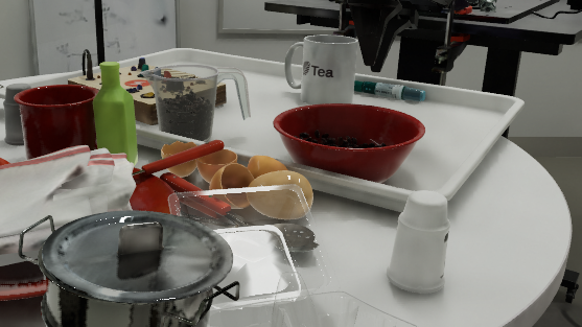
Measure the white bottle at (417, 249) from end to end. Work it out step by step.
Actual size: about 7.8 cm
Endpoints: (414, 292), (423, 190)
Size in pixels = sqrt((423 - 414)^2 + (292 - 190)^2) = 102 px
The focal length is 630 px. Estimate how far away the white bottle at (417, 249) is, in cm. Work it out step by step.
Depth = focal length * actual size / size in pixels = 630 * 7.8 / 102 = 48.2 cm
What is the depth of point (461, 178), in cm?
62.3
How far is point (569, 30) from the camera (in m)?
1.002
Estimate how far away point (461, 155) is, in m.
0.761
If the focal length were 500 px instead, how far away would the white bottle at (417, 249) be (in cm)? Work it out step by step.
Depth = focal length * actual size / size in pixels = 500 * 7.8 / 102 = 38.2 cm
